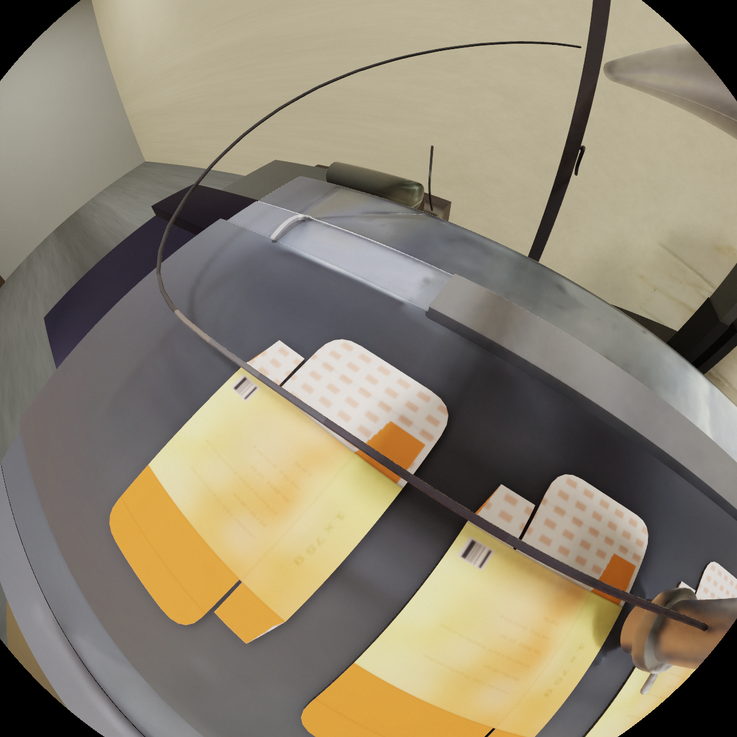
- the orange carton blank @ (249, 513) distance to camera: 143mm.
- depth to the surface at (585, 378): 166mm.
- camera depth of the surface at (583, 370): 169mm.
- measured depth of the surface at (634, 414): 151mm.
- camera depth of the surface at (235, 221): 281mm.
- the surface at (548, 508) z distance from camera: 138mm.
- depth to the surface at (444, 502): 87mm.
